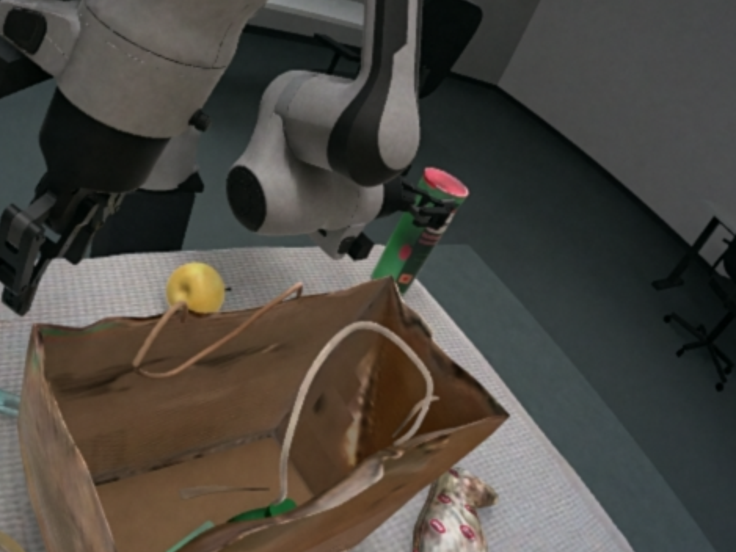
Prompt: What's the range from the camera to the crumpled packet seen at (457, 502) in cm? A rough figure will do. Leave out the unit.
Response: 59

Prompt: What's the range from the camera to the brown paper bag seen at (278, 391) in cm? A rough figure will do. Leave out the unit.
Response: 53

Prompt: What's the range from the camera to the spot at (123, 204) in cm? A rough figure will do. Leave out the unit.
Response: 84

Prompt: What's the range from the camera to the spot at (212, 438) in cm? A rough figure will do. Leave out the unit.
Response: 53

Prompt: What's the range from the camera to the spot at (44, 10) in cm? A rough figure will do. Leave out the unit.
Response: 23

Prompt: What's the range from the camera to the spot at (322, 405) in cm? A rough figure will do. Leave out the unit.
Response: 54

